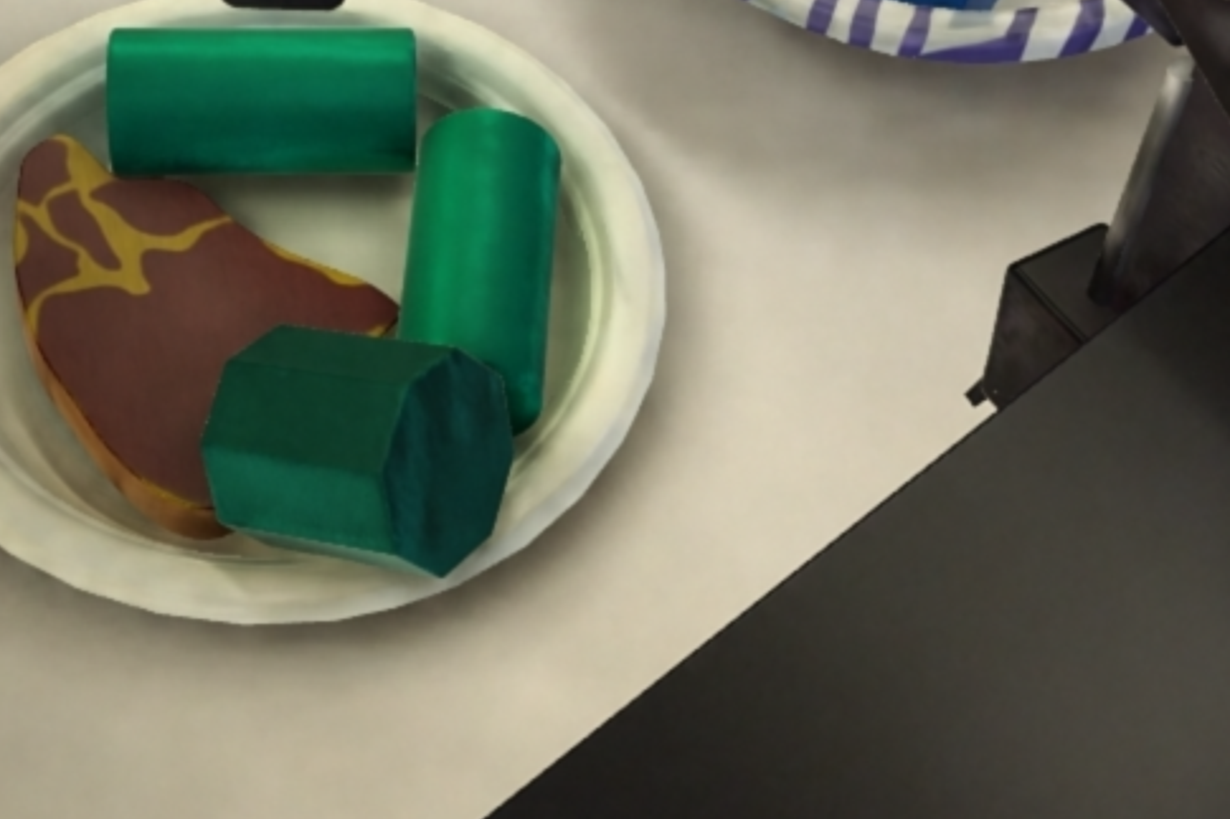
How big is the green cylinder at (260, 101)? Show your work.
Physical size ≈ 5.9 cm
Edges: (106, 101), (415, 101)
Apparent size = 415 − 106 = 309 px
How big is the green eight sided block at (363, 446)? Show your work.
Physical size ≈ 5.4 cm
Edges: (208, 417), (509, 474)
Apparent size = √((509 − 208)² + (474 − 417)²) = 306 px
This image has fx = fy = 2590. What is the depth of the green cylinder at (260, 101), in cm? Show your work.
Distance from the camera = focal length × physical size / apparent size = 2590 × 5.9 / 309 = 49.5 cm
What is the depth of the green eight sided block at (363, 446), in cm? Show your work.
Distance from the camera = focal length × physical size / apparent size = 2590 × 5.4 / 306 = 45.7 cm
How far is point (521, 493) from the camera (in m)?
0.471
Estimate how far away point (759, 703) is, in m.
0.304
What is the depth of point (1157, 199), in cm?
37.2
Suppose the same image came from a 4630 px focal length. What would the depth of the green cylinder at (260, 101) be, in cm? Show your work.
Distance from the camera = focal length × physical size / apparent size = 4630 × 5.9 / 309 = 88.4 cm
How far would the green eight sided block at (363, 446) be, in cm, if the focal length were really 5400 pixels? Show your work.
Distance from the camera = focal length × physical size / apparent size = 5400 × 5.4 / 306 = 95.3 cm
